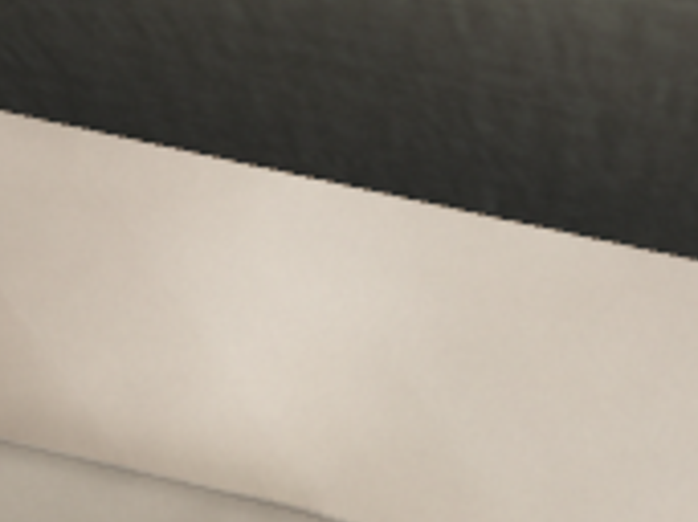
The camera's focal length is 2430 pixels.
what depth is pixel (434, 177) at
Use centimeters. 41.4
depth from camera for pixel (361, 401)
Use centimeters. 24.3
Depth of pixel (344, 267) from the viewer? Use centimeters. 24.8
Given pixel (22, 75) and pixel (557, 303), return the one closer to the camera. pixel (557, 303)
